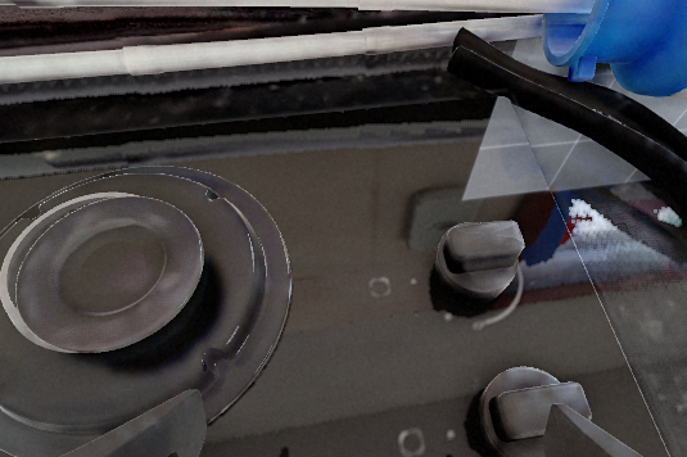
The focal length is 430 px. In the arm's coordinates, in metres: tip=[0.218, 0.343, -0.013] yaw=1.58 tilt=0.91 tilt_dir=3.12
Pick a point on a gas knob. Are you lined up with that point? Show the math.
Gas knob: at (478, 256)
Spot straight below the gripper: (370, 443)
Error right in the picture: about 0.041 m
Error up in the picture: about 0.073 m
Picture right, in the arm's axes = (cos(yaw), sin(yaw)) = (cos(1.58), sin(1.58)) = (-0.009, 1.000)
Picture up, in the arm's axes = (-sin(yaw), cos(yaw)) = (-1.000, -0.009)
Move = error right * picture right + error up * picture up = 0.041 * (-0.009, 1.000) + 0.073 * (-1.000, -0.009) = (-0.073, 0.040) m
Target = tip + move = (0.218, 0.343) + (-0.073, 0.040) = (0.145, 0.383) m
Length of the move = sqrt((-0.073)^2 + 0.040^2) = 0.083 m
Lined up (within 0.02 m)? 0.083 >= 0.02, so no
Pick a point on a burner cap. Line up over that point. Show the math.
Burner cap: at (141, 261)
Spot straight below the gripper: (370, 443)
Error right in the picture: about -0.093 m
Error up in the picture: about 0.060 m
Picture right, in the arm's axes = (cos(yaw), sin(yaw)) = (cos(1.58), sin(1.58)) = (-0.009, 1.000)
Picture up, in the arm's axes = (-sin(yaw), cos(yaw)) = (-1.000, -0.009)
Move = error right * picture right + error up * picture up = -0.093 * (-0.009, 1.000) + 0.060 * (-1.000, -0.009) = (-0.059, -0.094) m
Target = tip + move = (0.218, 0.343) + (-0.059, -0.094) = (0.159, 0.249) m
Length of the move = sqrt((-0.059)^2 + (-0.094)^2) = 0.111 m
Lined up already (within 0.02 m)? 0.111 >= 0.02, so no
